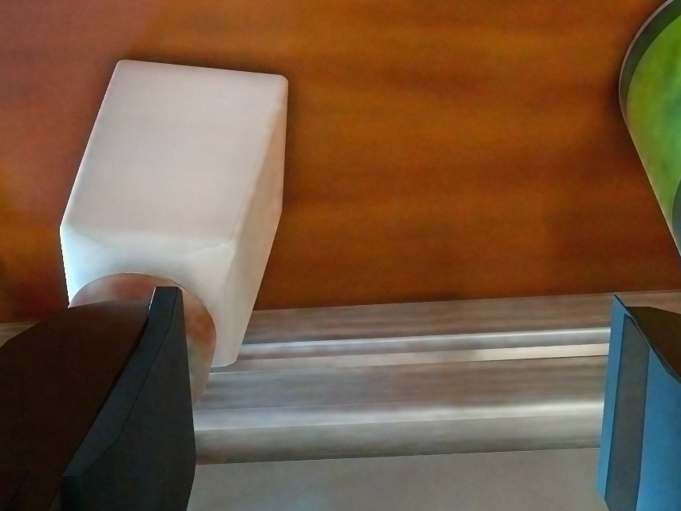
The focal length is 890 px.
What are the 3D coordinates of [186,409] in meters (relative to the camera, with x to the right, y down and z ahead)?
(-0.018, 0.018, 0.105)

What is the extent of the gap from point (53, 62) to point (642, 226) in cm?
13.7

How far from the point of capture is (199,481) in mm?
195

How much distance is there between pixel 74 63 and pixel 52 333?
0.111m

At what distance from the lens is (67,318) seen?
0.096 m

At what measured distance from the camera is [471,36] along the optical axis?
181 mm

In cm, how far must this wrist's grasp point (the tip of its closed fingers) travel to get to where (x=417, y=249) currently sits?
10.9

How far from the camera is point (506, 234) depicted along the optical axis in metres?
0.210

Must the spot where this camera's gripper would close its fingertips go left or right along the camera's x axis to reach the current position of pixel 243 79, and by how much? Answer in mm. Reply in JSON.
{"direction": "left", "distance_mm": 27}

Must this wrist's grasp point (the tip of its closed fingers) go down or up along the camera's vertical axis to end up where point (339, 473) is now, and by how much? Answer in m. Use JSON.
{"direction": "down", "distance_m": 0.031}

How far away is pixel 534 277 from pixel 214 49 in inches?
3.71

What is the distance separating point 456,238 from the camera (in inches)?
8.34

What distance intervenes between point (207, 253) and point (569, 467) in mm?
94

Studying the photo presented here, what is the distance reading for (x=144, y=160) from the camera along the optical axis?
0.160m

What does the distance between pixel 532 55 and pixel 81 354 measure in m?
0.126

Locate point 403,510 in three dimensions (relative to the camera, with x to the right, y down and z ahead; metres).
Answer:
(0.013, 0.053, 0.183)

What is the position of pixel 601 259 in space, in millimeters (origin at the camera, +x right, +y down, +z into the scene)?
(63, 1, 214)

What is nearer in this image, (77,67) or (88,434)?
(88,434)

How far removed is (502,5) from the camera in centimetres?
17.6

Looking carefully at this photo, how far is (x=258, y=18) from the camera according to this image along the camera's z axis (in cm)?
18.1

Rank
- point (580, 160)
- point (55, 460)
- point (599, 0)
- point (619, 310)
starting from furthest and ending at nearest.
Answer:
point (580, 160) → point (599, 0) → point (619, 310) → point (55, 460)

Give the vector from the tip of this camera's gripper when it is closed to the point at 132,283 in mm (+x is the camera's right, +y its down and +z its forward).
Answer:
(-39, -12, 31)

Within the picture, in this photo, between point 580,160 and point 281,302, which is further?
point 281,302

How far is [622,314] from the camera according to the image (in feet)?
0.327

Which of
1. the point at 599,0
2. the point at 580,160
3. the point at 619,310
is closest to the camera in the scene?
the point at 619,310

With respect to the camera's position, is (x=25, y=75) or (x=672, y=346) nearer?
(x=672, y=346)

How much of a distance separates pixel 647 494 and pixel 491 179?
0.387 ft
